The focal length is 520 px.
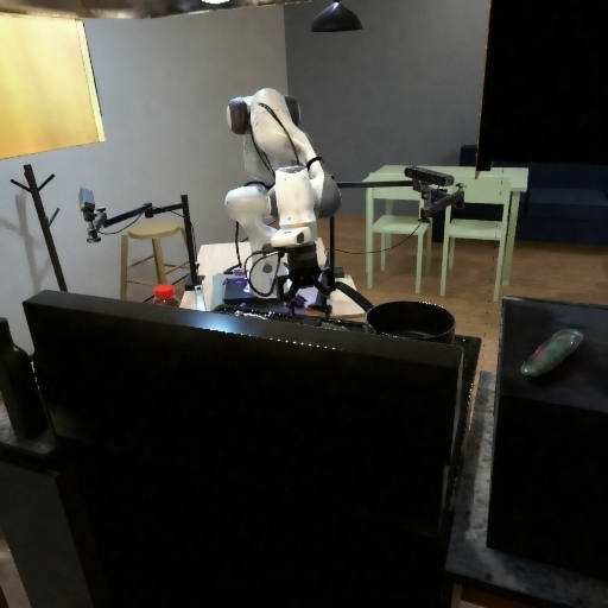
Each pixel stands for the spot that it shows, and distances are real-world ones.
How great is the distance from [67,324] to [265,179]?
95.1 centimetres

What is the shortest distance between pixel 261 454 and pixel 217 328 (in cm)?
22.3

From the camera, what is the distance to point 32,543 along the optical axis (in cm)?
120.7

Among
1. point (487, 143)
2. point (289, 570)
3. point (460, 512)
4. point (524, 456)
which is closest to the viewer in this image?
point (487, 143)

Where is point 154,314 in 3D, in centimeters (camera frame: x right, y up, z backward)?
(-24.3, -1.6, -85.1)

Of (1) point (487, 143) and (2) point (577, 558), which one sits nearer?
(1) point (487, 143)

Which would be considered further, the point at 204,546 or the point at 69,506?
the point at 69,506

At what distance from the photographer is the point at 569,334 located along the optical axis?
2.569 feet

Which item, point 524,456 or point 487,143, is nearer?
point 487,143

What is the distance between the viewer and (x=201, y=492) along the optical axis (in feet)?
3.191

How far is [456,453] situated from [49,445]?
0.825 metres

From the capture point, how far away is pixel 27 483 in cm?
111.0

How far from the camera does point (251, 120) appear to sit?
1419 millimetres

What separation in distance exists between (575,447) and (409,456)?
21.7cm

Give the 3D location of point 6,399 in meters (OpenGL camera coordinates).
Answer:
(-0.618, -0.199, -1.085)

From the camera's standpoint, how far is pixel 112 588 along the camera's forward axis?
1241 millimetres

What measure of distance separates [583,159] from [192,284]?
1768 mm

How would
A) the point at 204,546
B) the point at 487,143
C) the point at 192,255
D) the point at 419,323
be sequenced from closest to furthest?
the point at 487,143 < the point at 204,546 < the point at 419,323 < the point at 192,255

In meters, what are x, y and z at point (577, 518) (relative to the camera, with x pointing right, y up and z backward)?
(0.384, -0.300, -0.731)

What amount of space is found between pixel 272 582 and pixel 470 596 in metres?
0.815

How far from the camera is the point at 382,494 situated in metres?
0.784

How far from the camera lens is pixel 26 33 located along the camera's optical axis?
88.6 centimetres

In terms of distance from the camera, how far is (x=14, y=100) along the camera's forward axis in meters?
0.880
